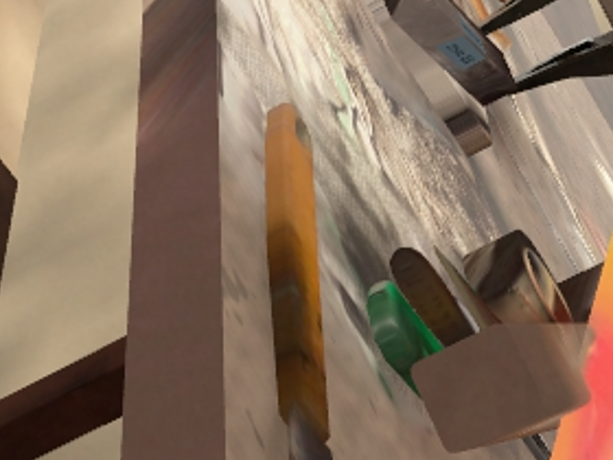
Do you think point (436, 51) or point (482, 14) is closer to the camera?
Point (436, 51)

Using depth, how far is point (388, 296) from point (449, 296) in centimetres?
6.6 cm

State how much farther from the camera point (401, 55) is than point (449, 296). Use centimetres.
22.0 cm

